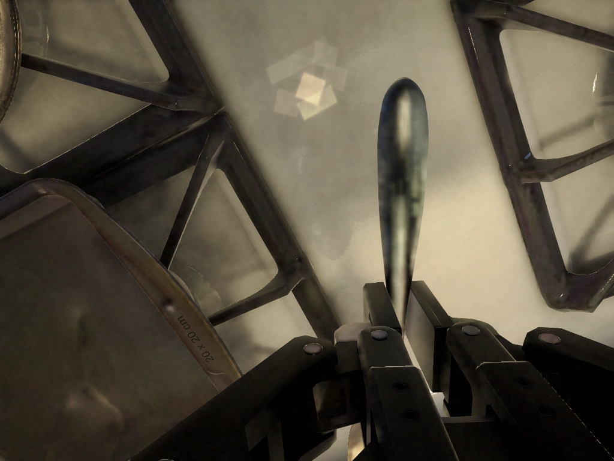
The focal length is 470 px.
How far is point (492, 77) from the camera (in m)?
0.272
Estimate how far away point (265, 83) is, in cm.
27.7
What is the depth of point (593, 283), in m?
0.309
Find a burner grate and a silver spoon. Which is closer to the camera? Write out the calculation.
Burner grate: at (180, 106), depth ≈ 25.2 cm
Silver spoon: at (394, 152), depth ≈ 13.6 cm
Comparison: 13.6 < 25.2
Closer: silver spoon
